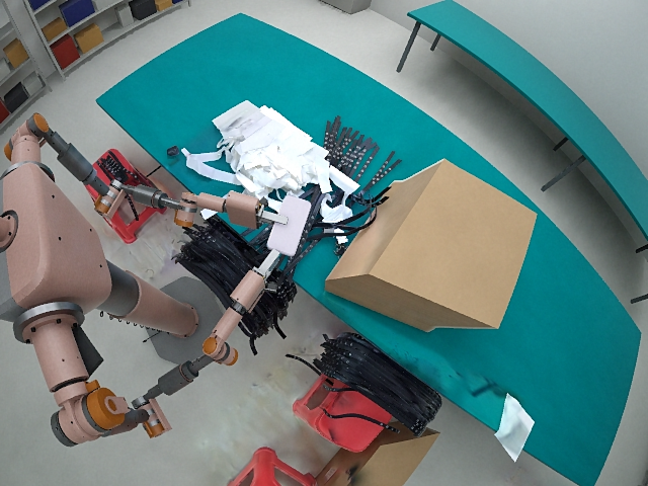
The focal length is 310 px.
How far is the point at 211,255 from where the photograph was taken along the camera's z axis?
46.38 inches

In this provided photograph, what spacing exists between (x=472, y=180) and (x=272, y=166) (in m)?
0.76

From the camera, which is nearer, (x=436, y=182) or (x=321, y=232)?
(x=436, y=182)

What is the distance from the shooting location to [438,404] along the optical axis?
1.11 metres

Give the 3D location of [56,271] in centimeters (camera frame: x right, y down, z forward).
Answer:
(-48.4, 5.2, 40.6)

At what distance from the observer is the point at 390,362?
1.14 meters

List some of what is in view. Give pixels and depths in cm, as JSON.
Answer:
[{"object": "cardboard box", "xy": [459, 278], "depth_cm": 84.0}, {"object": "empty red plastic stool", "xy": [261, 466], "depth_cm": 123.1}, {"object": "phone", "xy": [295, 209], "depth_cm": 87.4}]

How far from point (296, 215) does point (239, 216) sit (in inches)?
6.32

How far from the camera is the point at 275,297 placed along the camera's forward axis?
1.22 m

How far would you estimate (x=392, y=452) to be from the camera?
47.05 inches

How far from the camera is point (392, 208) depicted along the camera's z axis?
3.459ft

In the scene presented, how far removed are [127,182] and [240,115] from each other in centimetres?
76.6

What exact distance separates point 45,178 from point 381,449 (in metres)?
1.58

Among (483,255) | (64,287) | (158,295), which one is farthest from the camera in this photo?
(158,295)

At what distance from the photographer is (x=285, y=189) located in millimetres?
1246

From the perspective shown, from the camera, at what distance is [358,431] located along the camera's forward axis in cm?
117.5

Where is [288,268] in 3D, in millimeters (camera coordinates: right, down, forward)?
(-133, 96, 1132)

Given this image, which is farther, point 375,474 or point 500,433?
point 375,474
